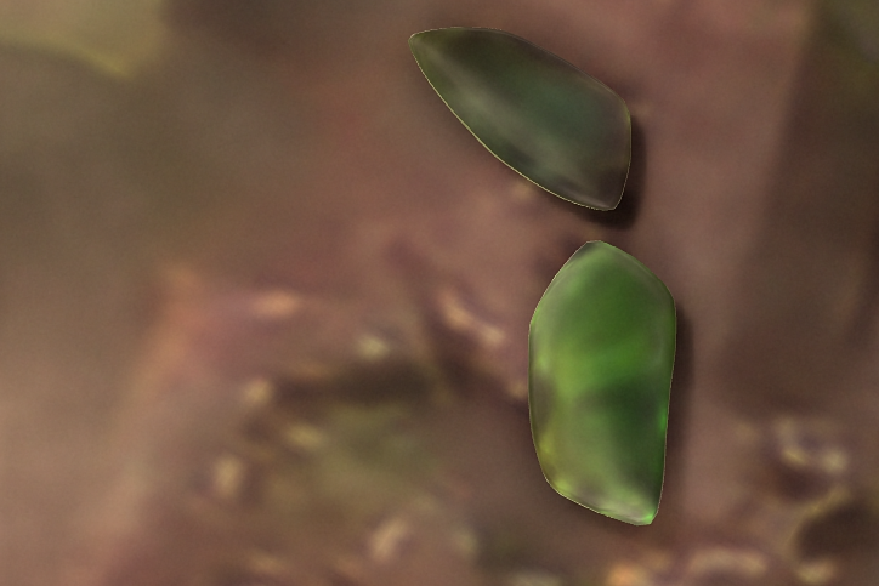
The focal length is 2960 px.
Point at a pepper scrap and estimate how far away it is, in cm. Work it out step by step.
Location: (563, 120)
Opposite edges: (410, 37), (628, 168)
Size in pixels = sqrt((628 - 410)^2 + (168 - 37)^2) = 254 px
Actual size ≈ 4.7 cm
Depth = focal length * actual size / size in pixels = 2960 * 4.7 / 254 = 54.8 cm
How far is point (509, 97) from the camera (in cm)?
53.7
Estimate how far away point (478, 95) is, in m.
0.538
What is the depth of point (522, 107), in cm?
53.6
